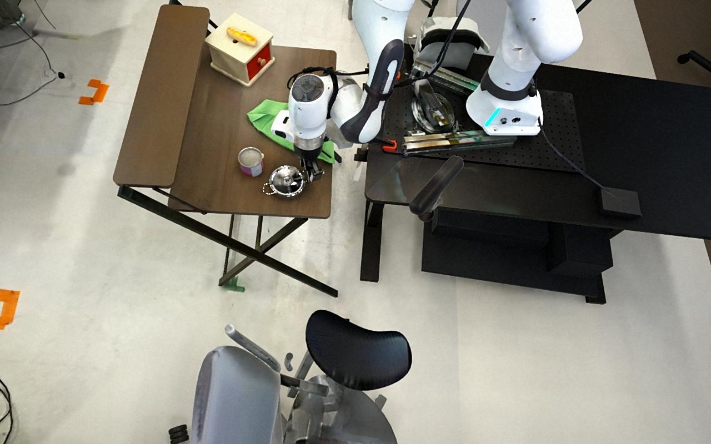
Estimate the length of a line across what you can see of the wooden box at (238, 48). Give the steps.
Actual size ≈ 19.7 cm
Edge pixels: (211, 33), (269, 66)
Size in the image = √((269 - 211)² + (66 - 33)²) = 67 px
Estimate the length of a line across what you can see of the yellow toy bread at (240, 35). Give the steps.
Actual size ≈ 9.8 cm
Edge pixels: (226, 30), (257, 42)
Size in the image = √((257 - 226)² + (42 - 30)²) = 33 px
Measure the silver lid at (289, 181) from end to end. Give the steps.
Actual size ≈ 9.8 cm
Edge pixels: (269, 181), (304, 181)
Size in the image = 304 - 269 = 35 px
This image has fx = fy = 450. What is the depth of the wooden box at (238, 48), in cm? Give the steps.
Distance from the camera = focal length · actual size / size in the image = 450 · 19.7 / 67 = 132.3 cm
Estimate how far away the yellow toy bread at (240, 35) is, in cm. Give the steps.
Distance from the camera = focal length · actual size / size in the image = 450 · 9.8 / 33 = 133.6 cm
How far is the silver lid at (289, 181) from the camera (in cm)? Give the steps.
Distance from the camera = focal length · actual size / size in the image = 450 · 9.8 / 35 = 126.0 cm
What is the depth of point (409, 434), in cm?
170.7
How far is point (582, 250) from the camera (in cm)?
176.0
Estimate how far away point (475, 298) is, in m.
1.97
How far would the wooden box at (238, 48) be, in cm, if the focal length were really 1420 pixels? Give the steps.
Distance from the camera = focal length · actual size / size in the image = 1420 · 19.7 / 67 = 417.5 cm
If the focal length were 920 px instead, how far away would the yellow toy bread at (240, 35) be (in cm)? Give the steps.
Distance from the camera = focal length · actual size / size in the image = 920 · 9.8 / 33 = 273.2 cm
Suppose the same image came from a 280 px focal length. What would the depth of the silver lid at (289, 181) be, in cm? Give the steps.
Distance from the camera = focal length · actual size / size in the image = 280 · 9.8 / 35 = 78.4 cm
